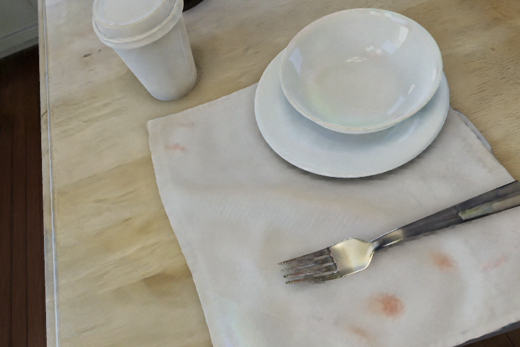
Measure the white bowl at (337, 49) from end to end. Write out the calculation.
Actual span ≈ 13.7 cm
Endpoints: (279, 71), (442, 71)
Span in pixels = 442 - 279 = 163 px
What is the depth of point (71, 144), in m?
0.500
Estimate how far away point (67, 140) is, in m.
0.506
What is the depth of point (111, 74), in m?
0.544
